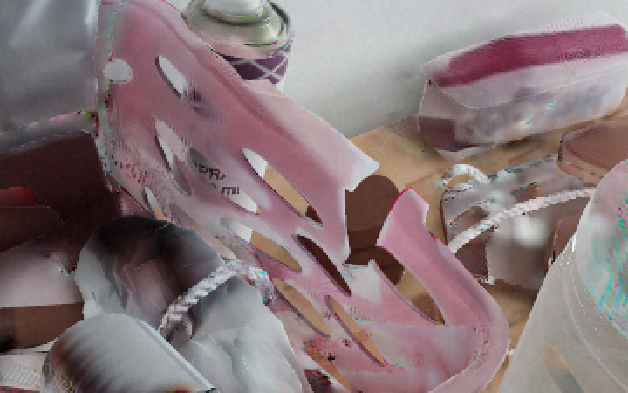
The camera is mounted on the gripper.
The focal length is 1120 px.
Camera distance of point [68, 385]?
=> around 39.0 cm
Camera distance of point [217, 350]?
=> around 45.7 cm
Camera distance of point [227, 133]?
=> around 48.5 cm
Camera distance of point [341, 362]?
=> around 49.6 cm
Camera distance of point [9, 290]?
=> around 48.7 cm
